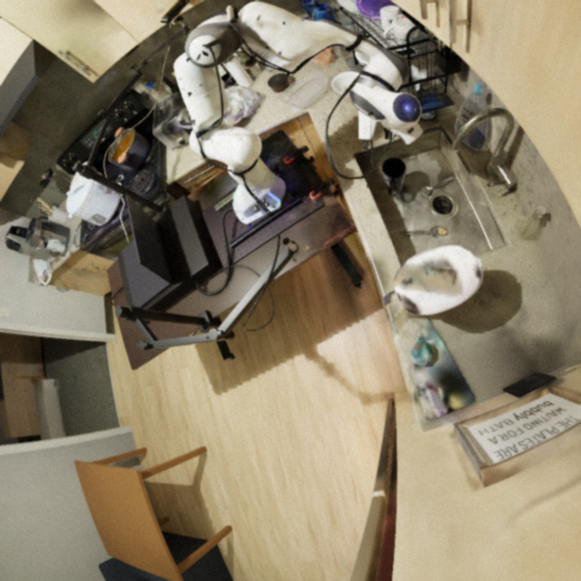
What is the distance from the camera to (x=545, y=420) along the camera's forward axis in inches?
15.36

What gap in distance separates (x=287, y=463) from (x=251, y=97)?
217.0 centimetres

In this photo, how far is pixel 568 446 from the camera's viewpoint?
276mm

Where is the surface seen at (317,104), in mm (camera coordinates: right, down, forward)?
(118, -821, 1118)

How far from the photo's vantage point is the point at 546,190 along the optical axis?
59.3 centimetres

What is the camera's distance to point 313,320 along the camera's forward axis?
186.5cm

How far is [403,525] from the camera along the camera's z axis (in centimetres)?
31.4

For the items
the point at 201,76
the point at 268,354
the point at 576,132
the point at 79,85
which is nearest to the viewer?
the point at 576,132

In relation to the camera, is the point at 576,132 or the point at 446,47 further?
the point at 446,47

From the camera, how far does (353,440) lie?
1642mm

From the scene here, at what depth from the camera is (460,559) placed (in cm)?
19.2

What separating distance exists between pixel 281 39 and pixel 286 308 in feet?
5.32

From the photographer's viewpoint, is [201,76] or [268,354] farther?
[268,354]

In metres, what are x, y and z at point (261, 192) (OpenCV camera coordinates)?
(-0.099, -0.341, 0.976)

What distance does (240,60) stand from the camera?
1.24 m

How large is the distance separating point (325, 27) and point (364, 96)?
0.19 meters

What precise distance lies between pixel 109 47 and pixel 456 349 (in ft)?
5.74
